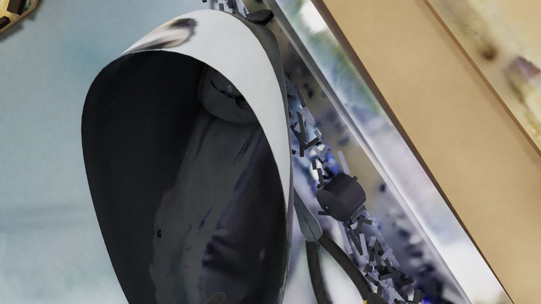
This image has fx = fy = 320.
The image puts the dark pliers seen at (x=307, y=217) at a depth of 22.9 cm.
A string stretched from the spot at (x=255, y=109) to the dark pliers seen at (x=307, y=217) would measure 11.8 cm.
The scene depth at the spot at (x=391, y=277) is 21.1 cm.
Of the spot at (x=143, y=91) and the spot at (x=240, y=136), the one farther from the camera is the spot at (x=240, y=136).
The camera's distance to the spot at (x=198, y=177) comes out to 24.4 cm.
